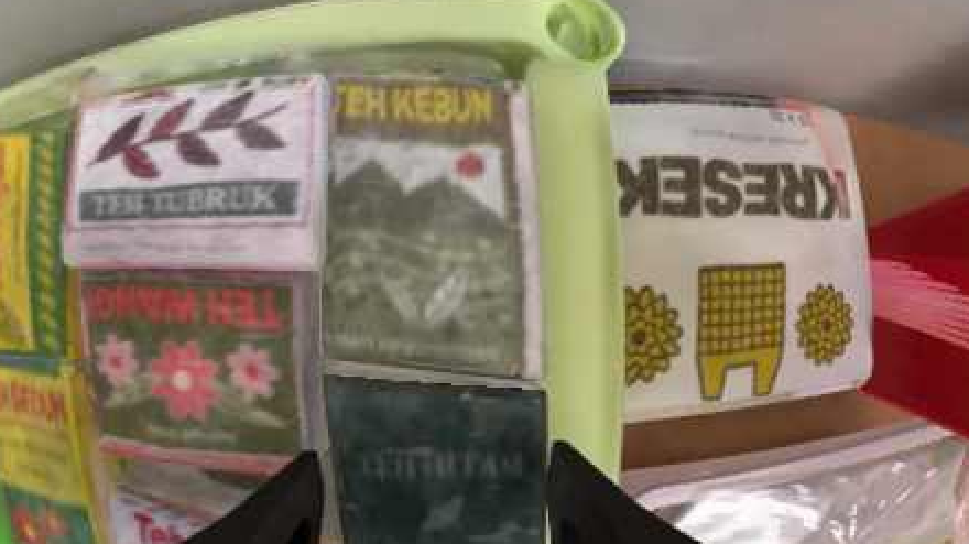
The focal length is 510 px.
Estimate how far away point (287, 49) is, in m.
0.12
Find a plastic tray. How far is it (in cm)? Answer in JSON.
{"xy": [870, 441], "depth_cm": 14.9}
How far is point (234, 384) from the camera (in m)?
0.12
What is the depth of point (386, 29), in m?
0.12
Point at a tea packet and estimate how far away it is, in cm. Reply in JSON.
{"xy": [419, 291], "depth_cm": 11.4}
